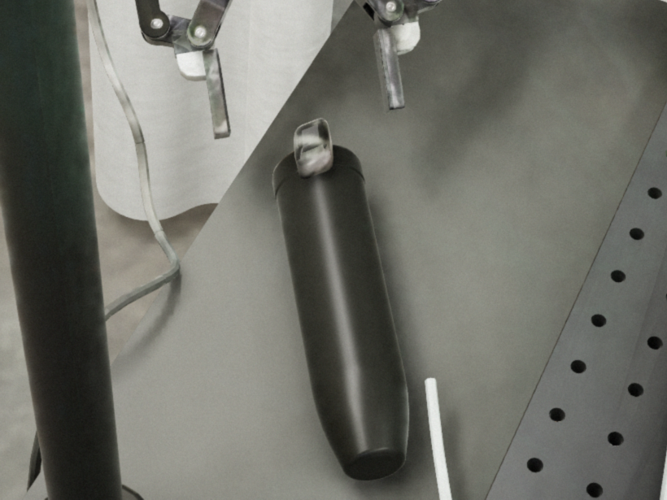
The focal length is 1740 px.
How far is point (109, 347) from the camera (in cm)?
176.5
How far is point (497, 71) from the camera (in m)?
0.853
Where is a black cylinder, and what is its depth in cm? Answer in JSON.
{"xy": [333, 243], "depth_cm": 73.1}
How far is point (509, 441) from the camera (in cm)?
72.0
